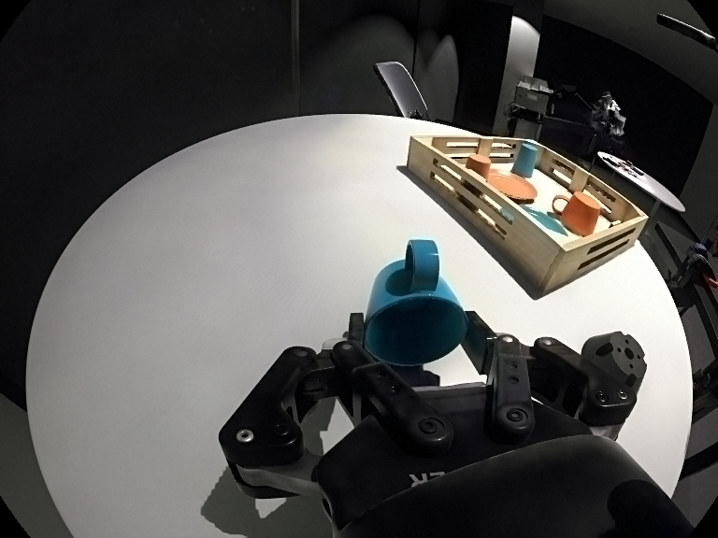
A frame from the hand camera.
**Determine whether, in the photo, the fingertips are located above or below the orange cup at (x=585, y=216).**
Below.

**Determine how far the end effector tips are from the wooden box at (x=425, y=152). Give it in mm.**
285 mm.

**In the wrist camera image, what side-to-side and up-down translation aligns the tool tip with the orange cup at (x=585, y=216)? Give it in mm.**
269 mm to the right; 66 mm up.

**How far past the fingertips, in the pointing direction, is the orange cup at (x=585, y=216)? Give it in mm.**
159 mm.

